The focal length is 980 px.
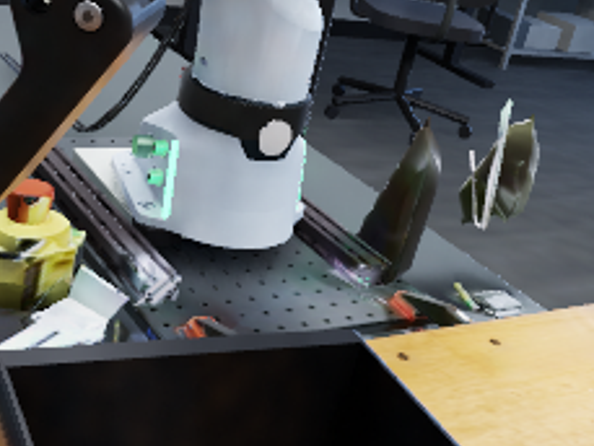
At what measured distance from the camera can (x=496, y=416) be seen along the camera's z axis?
1.904ft

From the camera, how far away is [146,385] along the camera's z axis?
311mm

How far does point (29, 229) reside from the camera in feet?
2.659

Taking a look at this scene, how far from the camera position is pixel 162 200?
93.5 centimetres

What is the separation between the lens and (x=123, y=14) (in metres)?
0.173

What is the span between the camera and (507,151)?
3.174 feet

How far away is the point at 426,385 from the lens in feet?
1.950

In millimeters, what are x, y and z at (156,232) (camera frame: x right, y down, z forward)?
(-132, 8, 915)

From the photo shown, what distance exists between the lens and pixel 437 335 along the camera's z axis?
2.146 feet

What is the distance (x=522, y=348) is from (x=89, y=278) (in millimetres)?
369

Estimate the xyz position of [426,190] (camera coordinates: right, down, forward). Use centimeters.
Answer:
(12.5, -3.2, 96.0)

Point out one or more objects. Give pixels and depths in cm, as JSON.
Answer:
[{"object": "emergency stop button", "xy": [45, 247], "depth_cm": 80.9}, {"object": "dark olive panel", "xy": [416, 190], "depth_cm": 95.7}]
